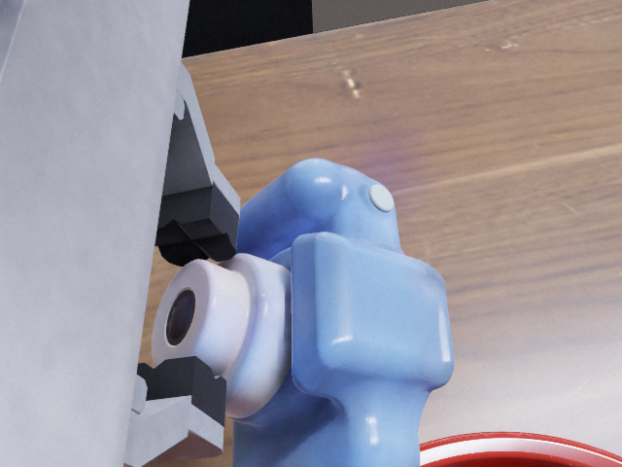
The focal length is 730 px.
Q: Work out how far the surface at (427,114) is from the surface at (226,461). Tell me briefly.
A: ~18.7 cm
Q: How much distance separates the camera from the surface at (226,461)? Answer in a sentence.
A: The surface at (226,461) sits about 27.1 cm away.
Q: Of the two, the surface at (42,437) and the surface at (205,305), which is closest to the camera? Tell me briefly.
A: Should be the surface at (42,437).
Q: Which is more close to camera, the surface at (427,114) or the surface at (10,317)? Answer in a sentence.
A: The surface at (10,317) sits closer.
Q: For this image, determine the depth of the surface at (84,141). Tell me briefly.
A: Somewhere near 9.8 cm.
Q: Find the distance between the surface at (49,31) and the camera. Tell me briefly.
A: 9.5 cm from the camera.
